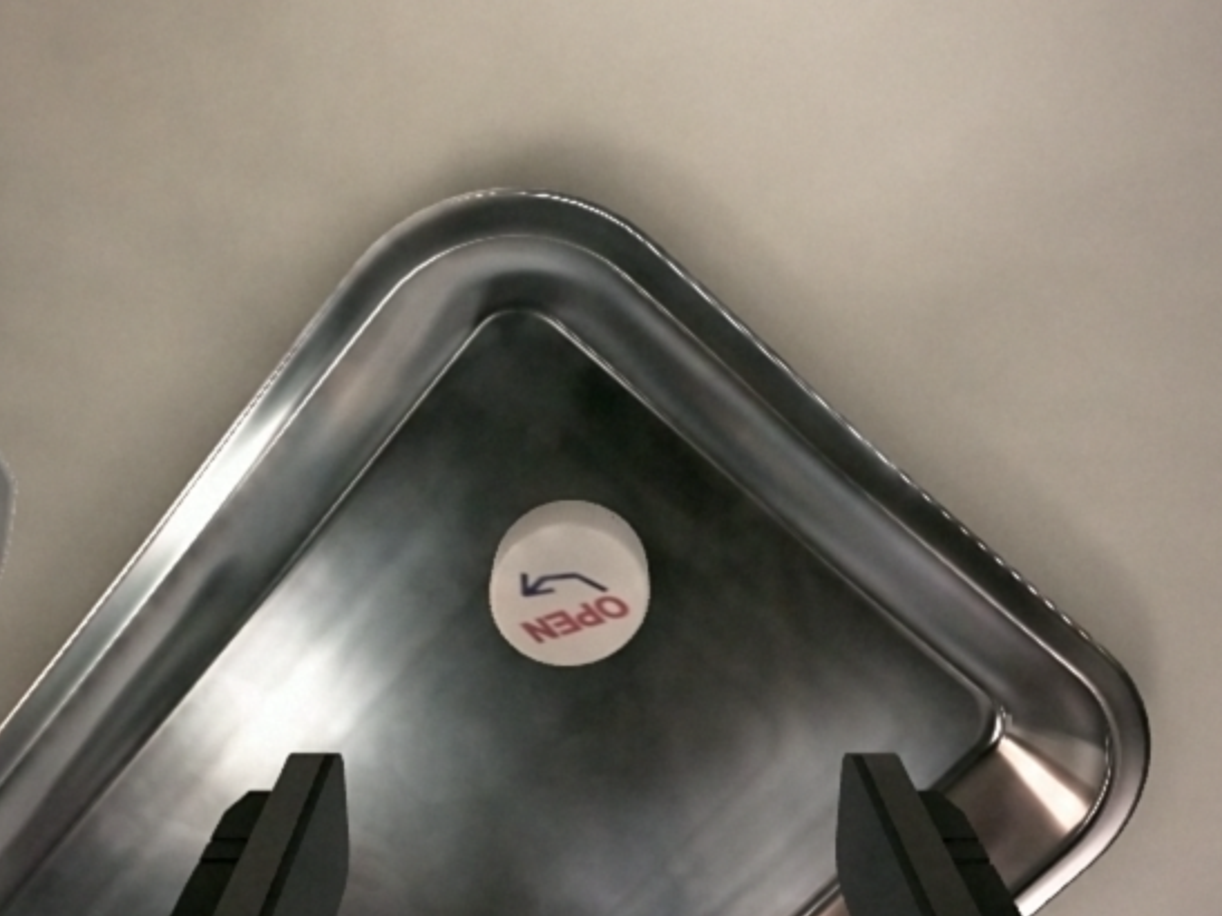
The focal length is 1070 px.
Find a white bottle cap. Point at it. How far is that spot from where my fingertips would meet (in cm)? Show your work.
Where the fingertips would meet: at (592, 801), depth ~ 15.7 cm
White bottle cap: at (568, 555), depth ~ 20.8 cm
Ahead = object depth - fingertip depth = 20.8 - 15.7 = 5.1 cm
Right of the fingertips ~ -0.4 cm
Down from the fingertips ~ -3.0 cm
Straight-line distance = sqrt(ahead**2 + right**2 + down**2) = sqrt(5.1**2 + (-0.4)**2 + (-3.0)**2) = 5.9 cm
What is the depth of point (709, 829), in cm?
24.1
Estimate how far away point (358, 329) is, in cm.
18.6
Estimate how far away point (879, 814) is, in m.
0.136
